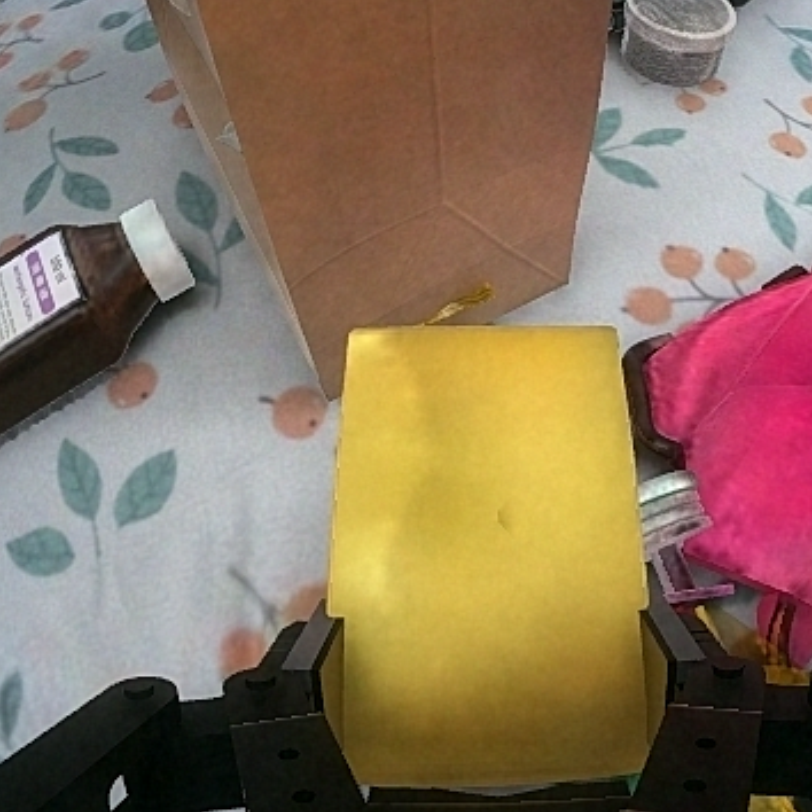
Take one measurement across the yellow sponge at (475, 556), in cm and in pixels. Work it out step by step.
Physical size ≈ 6.1 cm
Opposite edges: (330, 556), (644, 556)
Apparent size = 644 - 330 = 314 px
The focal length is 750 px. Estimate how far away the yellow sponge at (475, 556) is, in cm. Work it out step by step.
Distance from the camera = focal length * physical size / apparent size = 750 * 6.1 / 314 = 14.6 cm
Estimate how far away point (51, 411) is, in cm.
27.3
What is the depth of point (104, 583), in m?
0.244
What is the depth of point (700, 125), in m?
0.351
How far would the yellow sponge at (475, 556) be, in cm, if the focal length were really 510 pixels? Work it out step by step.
Distance from the camera = focal length * physical size / apparent size = 510 * 6.1 / 314 = 9.9 cm
